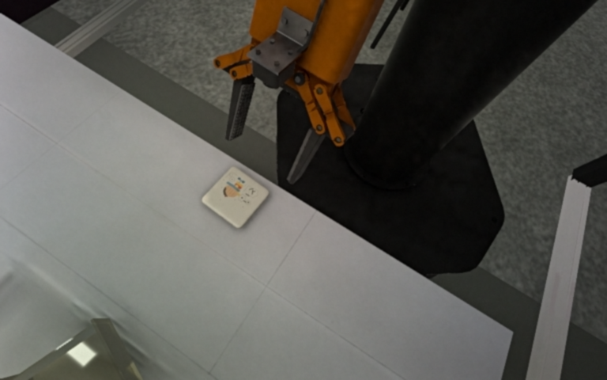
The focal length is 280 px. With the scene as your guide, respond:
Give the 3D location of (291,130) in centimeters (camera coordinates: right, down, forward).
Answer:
(-2.6, -12.9, 60.3)

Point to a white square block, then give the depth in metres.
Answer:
[224,199], 0.317 metres

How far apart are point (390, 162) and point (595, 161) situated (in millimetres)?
1060

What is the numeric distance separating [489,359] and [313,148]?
0.280 metres

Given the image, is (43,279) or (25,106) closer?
(43,279)

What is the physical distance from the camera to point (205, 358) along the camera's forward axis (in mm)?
263

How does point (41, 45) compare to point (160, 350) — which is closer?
point (160, 350)

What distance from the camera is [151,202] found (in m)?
0.315

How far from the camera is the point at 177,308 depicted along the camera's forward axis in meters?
0.276

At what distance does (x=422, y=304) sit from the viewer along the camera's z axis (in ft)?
0.985

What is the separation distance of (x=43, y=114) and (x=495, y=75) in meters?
0.532

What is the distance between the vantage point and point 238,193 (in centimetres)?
32.2

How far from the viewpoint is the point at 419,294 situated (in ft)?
0.997

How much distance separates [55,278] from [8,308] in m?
0.043

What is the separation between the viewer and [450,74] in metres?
0.318

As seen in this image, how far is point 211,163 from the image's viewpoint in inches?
13.39

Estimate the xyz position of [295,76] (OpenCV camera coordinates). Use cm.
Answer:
(-0.6, -9.0, 22.2)

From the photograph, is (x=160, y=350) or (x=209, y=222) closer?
(x=160, y=350)
